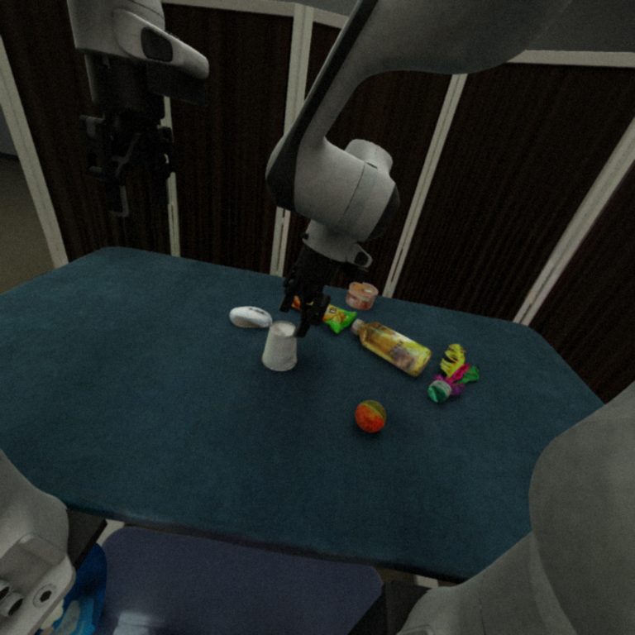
Is the colourful feather shuttlecock at 441,392 located more distant from the camera compared to the white computer mouse at 245,313? no
Of the two, the small orange green ball at 374,417 and point 631,155, which one is farther back? Reply in plain English. Point 631,155 is farther.
what depth is the white cup at 278,335 at
Reply in plain English. The camera is 576 mm from the white cup at 278,335.
At what distance from the camera does the yellow drink bottle at 370,333 appear? Reply in plain English. Roughly 692 mm from the viewpoint.
How far apart are point 505,470 and point 351,53 in real space, point to point? Reply in plain English. My estimate is 615 mm.
How much distance lies between the colourful feather shuttlecock at 441,392 and the small orange green ball at 374,417, point to point? Reply in plain English. About 184 mm.
Which sits in front relative to the camera, point 37,380 or point 186,509? Reply in plain English. Point 186,509, it seems.
